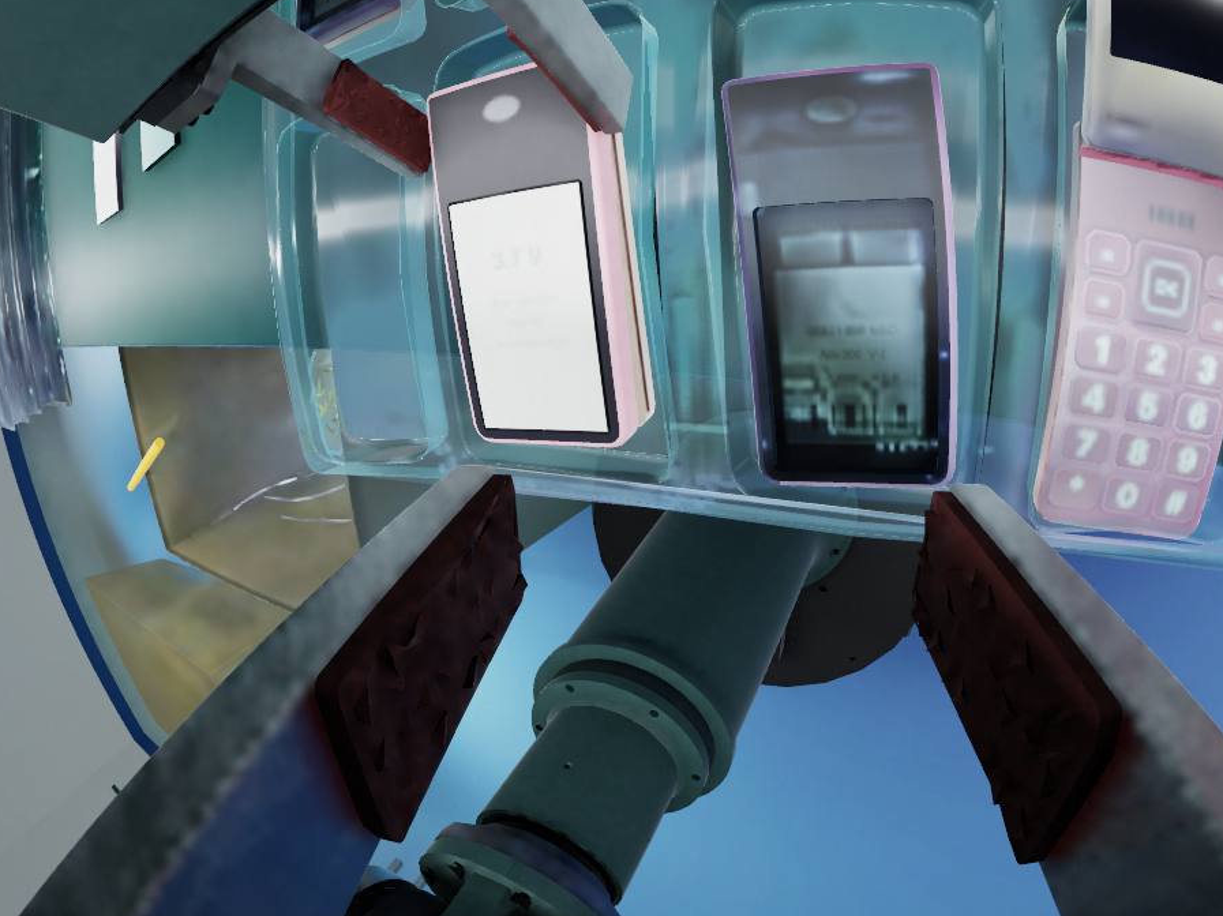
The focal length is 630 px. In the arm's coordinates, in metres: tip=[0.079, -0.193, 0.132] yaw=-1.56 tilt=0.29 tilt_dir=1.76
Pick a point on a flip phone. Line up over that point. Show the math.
Flip phone: at (517, 153)
Where the gripper would land: (826, 370)
Gap right in the image ≈ -0.078 m
Gap up in the image ≈ 0.056 m
Image right, in the arm's axes = (cos(yaw), sin(yaw)) = (cos(-1.56), sin(-1.56)) = (0.011, -1.000)
Image up, in the arm's axes = (-sin(yaw), cos(yaw)) = (1.000, 0.011)
Move = gap right × image right + gap up × image up = -0.078 × (0.011, -1.000) + 0.056 × (1.000, 0.011) = (0.055, 0.079) m
New position = tip + move = (0.079, -0.193) + (0.055, 0.079) = (0.134, -0.114) m
Distance to move = √(0.055² + 0.079²) = 0.096 m
Lined up before moving (within 0.02 m)? 0.096 ≥ 0.02, so no
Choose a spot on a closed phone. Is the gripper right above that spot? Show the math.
Closed phone: at (799, 180)
Where the gripper would land: (826, 370)
Gap right in the image ≈ -0.008 m
Gap up in the image ≈ 0.048 m
Image right, in the arm's axes = (cos(yaw), sin(yaw)) = (cos(-1.56), sin(-1.56)) = (0.011, -1.000)
Image up, in the arm's axes = (-sin(yaw), cos(yaw)) = (1.000, 0.011)
Move = gap right × image right + gap up × image up = -0.008 × (0.011, -1.000) + 0.048 × (1.000, 0.011) = (0.048, 0.009) m
New position = tip + move = (0.079, -0.193) + (0.048, 0.009) = (0.127, -0.184) m
Distance to move = √(0.048² + 0.009²) = 0.049 m
Lined up (within 0.02 m)? 0.049 ≥ 0.02, so no
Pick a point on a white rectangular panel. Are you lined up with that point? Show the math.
White rectangular panel: at (520, 360)
Where the gripper would land: (826, 370)
Gap right in the image ≈ -0.081 m
Gap up in the image ≈ -0.001 m
Image right, in the arm's axes = (cos(yaw), sin(yaw)) = (cos(-1.56), sin(-1.56)) = (0.011, -1.000)
Image up, in the arm's axes = (-sin(yaw), cos(yaw)) = (1.000, 0.011)
Move = gap right × image right + gap up × image up = -0.081 × (0.011, -1.000) + (-0.001) × (1.000, 0.011) = (-0.002, 0.081) m
New position = tip + move = (0.079, -0.193) + (-0.002, 0.081) = (0.077, -0.112) m
Distance to move = √((-0.002)² + 0.081²) = 0.081 m
Lined up (within 0.02 m)? 0.081 ≥ 0.02, so no
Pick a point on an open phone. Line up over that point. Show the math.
Open phone: at (1130, 356)
Where the gripper would land: (826, 370)
Gap right in the image ≈ 0.080 m
Gap up in the image ≈ 0.016 m
Image right, in the arm's axes = (cos(yaw), sin(yaw)) = (cos(-1.56), sin(-1.56)) = (0.011, -1.000)
Image up, in the arm's axes = (-sin(yaw), cos(yaw)) = (1.000, 0.011)
Move = gap right × image right + gap up × image up = 0.080 × (0.011, -1.000) + 0.016 × (1.000, 0.011) = (0.017, -0.080) m
New position = tip + move = (0.079, -0.193) + (0.017, -0.080) = (0.096, -0.273) m
Distance to move = √(0.017² + (-0.080)²) = 0.082 m
Lined up before moving (within 0.02 m)? 0.082 ≥ 0.02, so no
